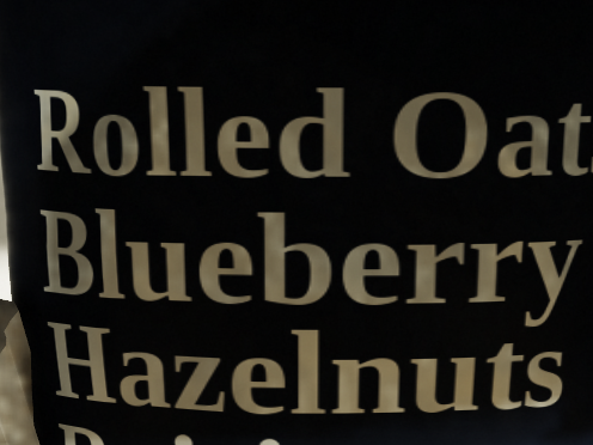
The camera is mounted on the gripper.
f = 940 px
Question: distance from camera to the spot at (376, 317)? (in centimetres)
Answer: 8 cm

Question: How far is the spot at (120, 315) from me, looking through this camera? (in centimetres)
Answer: 8 cm

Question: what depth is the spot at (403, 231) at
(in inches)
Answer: 3 in

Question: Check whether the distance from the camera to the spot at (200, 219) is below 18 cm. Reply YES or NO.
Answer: YES

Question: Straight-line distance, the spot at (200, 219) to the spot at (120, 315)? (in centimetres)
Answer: 1 cm

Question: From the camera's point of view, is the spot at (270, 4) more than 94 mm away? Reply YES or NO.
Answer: NO

